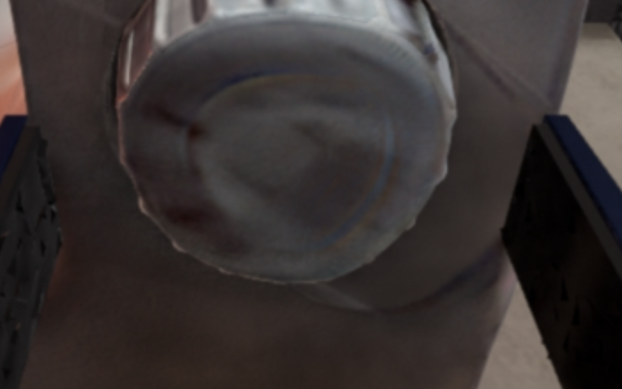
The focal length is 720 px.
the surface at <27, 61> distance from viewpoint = 12.6 centimeters
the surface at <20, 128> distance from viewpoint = 10.7 centimeters
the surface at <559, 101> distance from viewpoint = 14.0 centimeters
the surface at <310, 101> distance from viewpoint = 11.7 centimeters
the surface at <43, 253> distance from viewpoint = 11.2 centimeters
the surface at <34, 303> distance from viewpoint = 11.0 centimeters
